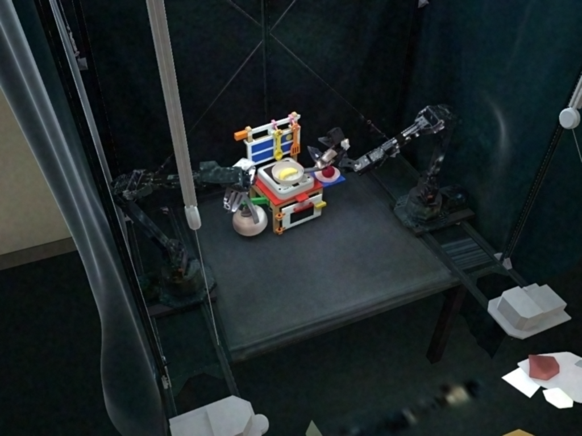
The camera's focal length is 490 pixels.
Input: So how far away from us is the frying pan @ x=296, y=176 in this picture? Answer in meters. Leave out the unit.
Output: 1.82
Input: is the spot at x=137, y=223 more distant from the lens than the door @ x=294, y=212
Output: No
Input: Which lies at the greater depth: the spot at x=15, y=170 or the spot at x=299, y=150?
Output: spot at x=15, y=170
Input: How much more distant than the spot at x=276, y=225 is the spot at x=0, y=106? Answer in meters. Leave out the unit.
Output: 0.37
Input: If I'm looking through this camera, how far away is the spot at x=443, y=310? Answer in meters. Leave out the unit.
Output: 2.08
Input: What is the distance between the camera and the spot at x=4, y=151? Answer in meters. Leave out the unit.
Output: 2.33
